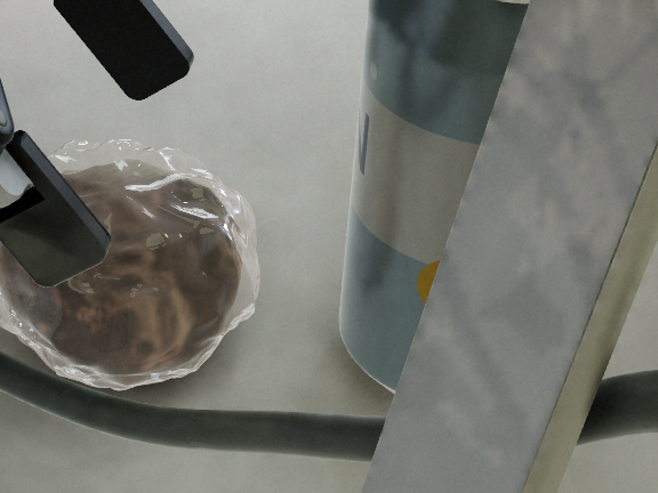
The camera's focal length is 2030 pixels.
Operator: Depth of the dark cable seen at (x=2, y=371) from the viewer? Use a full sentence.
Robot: From the look of it, the dark cable seen at (x=2, y=371) is 46.8 cm from the camera.
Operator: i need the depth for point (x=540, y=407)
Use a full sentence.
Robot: The distance between the camera and point (x=540, y=407) comes out to 27.5 cm.
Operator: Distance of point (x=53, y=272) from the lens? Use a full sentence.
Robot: Point (x=53, y=272) is at a depth of 49.1 cm.
